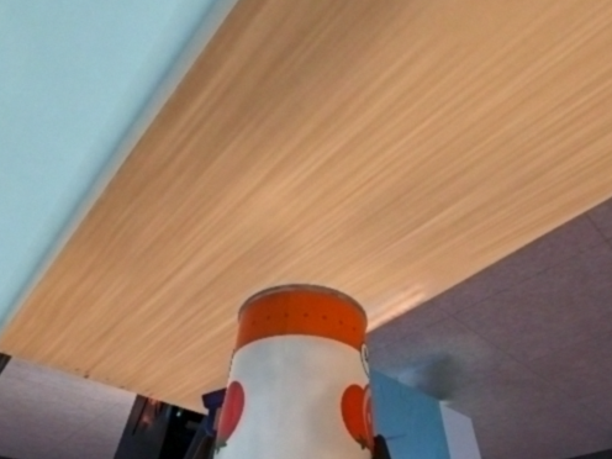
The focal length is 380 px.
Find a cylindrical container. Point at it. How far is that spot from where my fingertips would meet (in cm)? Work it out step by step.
Where the fingertips would meet: pixel (299, 447), depth: about 10.9 cm
Cylindrical container: pixel (307, 412), depth: about 9.6 cm
Ahead = object depth - fingertip depth = 9.6 - 10.9 = -1.3 cm
Right of the fingertips: about 0.3 cm
Down from the fingertips: about -1.7 cm
Distance = sqrt(ahead^2 + right^2 + down^2) = sqrt((-1.3)^2 + 0.3^2 + (-1.7)^2) = 2.2 cm
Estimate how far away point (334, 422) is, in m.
0.097
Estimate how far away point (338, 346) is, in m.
0.112
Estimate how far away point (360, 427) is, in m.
0.101
